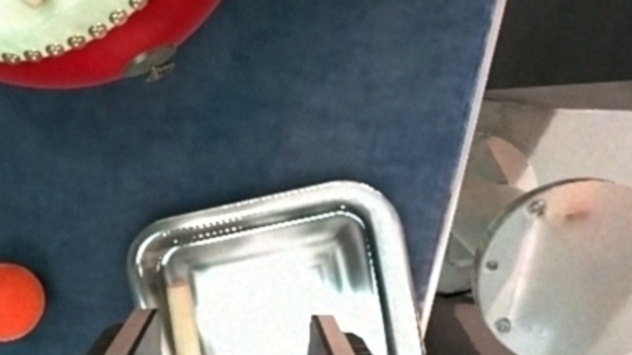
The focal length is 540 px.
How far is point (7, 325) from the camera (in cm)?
36.5
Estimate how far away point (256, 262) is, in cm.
37.7
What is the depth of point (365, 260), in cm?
36.6
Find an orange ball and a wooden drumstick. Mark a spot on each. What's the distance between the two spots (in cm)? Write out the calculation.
Orange ball: pixel (7, 289), depth ≈ 36.4 cm
Wooden drumstick: pixel (187, 337), depth ≈ 38.1 cm
Difference in the image plane ≈ 12.4 cm
Depth difference = 38.1 - 36.4 = 1.7 cm
Distance = sqrt(difference in the image plane^2 + depth difference^2) = sqrt(12.4^2 + 1.7^2) = 12.5 cm
